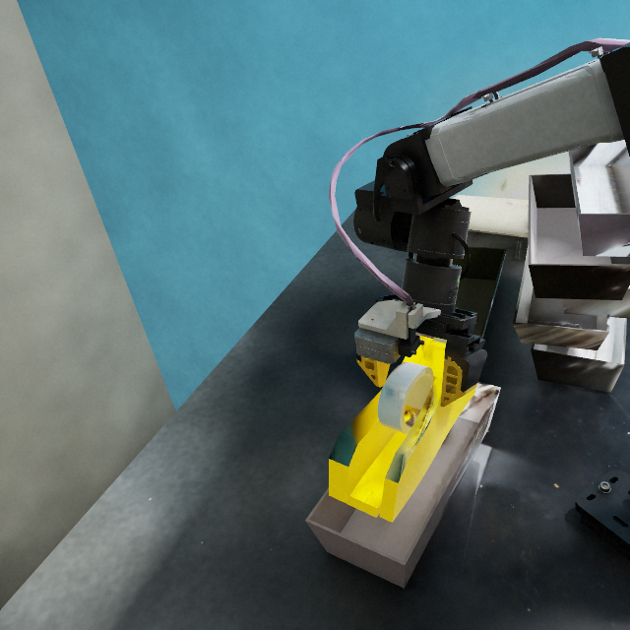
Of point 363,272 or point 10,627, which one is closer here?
point 10,627

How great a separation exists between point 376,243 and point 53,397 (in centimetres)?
137.3

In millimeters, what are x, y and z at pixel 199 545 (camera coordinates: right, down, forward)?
(-129, 257, 674)

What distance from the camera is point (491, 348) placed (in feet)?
2.865

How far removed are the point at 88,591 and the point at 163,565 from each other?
0.082 m

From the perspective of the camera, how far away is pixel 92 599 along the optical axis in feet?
2.098

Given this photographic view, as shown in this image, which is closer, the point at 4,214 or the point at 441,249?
the point at 441,249

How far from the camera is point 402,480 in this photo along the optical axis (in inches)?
22.45

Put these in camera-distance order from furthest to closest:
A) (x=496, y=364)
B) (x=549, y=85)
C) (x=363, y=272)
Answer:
(x=363, y=272)
(x=496, y=364)
(x=549, y=85)

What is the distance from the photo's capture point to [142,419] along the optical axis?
2072 millimetres

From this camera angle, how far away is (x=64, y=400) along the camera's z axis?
176.1cm

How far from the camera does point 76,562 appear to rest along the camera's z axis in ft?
2.234

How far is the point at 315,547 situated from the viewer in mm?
650

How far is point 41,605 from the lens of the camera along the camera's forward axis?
0.643m

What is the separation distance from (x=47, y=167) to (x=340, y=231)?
1.327 meters

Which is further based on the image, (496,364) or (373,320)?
(496,364)

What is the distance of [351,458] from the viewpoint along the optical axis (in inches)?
23.20

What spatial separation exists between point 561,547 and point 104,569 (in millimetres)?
486

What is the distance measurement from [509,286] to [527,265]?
0.142m

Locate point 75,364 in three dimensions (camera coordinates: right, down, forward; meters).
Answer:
(-0.705, 0.146, 1.779)

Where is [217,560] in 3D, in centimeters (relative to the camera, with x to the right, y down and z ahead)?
(-10.6, 26.6, 65.5)

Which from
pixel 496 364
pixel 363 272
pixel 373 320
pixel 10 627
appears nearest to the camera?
pixel 373 320

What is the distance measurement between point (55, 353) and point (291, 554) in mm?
1285
